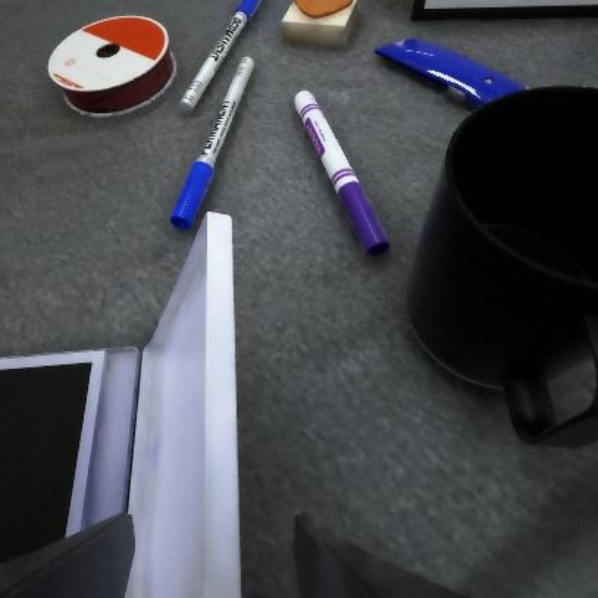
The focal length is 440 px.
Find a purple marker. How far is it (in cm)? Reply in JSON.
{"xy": [303, 100], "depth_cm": 30.7}
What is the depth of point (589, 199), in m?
0.179
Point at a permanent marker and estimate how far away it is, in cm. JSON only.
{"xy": [234, 31], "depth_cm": 37.1}
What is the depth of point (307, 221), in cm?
27.1
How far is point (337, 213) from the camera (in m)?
0.271
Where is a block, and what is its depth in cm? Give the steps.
Position in the image: (312, 22)
Edge pixels: (286, 12), (355, 19)
Apparent span = sqrt((355 - 286)**2 + (19 - 12)**2) = 69 px
Physical span ~ 5.7 cm
Depth = focal length * physical span / apparent span = 440 * 5.7 / 69 = 36.3 cm
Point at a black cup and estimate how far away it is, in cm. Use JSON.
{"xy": [520, 193], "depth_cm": 19.6}
